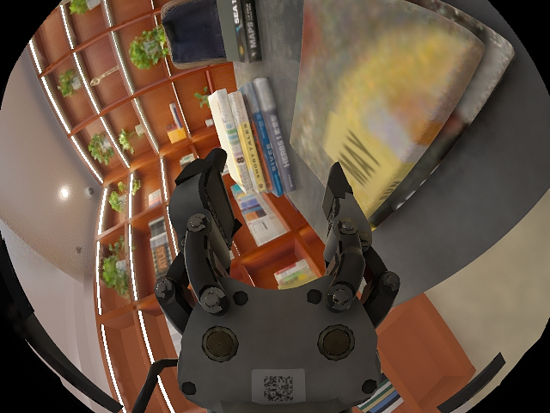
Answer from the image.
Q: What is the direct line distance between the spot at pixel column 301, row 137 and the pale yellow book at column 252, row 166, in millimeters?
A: 163 millimeters
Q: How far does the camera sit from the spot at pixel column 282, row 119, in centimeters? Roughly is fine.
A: 34 centimeters
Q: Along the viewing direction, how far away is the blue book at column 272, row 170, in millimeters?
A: 393 millimeters
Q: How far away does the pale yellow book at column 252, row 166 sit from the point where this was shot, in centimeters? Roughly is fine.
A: 38 centimeters
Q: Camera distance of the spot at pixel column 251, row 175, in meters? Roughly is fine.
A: 0.41 meters
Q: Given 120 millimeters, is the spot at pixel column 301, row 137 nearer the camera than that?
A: No
